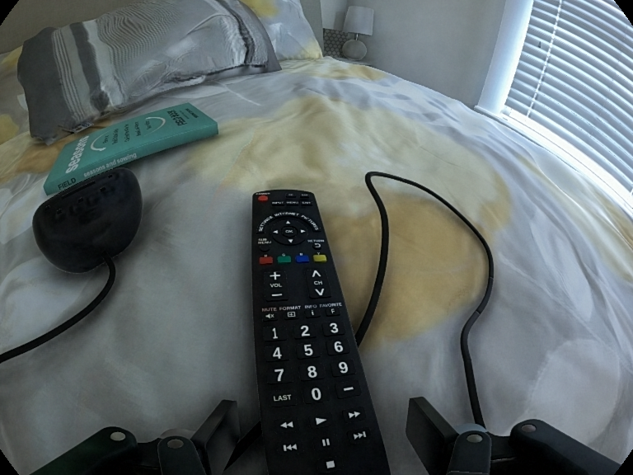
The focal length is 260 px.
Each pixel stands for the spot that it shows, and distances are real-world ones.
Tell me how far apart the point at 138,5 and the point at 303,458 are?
799 millimetres

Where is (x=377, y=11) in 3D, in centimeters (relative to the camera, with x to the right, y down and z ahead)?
(35.2, -129.2, 108.4)

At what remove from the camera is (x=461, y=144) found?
15.45 inches

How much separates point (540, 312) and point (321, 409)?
0.202 metres

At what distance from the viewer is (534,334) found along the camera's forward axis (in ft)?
0.483

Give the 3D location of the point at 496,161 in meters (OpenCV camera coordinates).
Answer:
(0.309, -0.131, 0.364)

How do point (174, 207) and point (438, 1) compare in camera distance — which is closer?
point (174, 207)

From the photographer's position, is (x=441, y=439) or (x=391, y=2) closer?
(x=441, y=439)

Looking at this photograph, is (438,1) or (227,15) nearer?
(227,15)

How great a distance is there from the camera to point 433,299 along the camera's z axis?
172 mm

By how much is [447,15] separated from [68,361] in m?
1.584

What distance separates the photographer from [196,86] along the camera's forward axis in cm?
48.6

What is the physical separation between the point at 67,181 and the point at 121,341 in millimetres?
222

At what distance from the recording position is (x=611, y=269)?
0.705 ft

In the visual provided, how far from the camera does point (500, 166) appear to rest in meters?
0.354

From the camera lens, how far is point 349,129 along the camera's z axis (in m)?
0.349

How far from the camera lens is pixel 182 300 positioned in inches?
5.49

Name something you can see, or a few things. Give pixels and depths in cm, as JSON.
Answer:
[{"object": "black remote control", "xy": [342, 425], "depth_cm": 9.0}, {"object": "teal book", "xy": [126, 143], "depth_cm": 24.2}, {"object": "gray striped pillow", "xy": [171, 39], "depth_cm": 37.2}, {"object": "black cord", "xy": [383, 265], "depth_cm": 16.8}, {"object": "bedside lamp", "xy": [354, 49], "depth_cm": 118.8}, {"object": "black corded electronic gadget", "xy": [75, 223], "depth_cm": 12.7}]
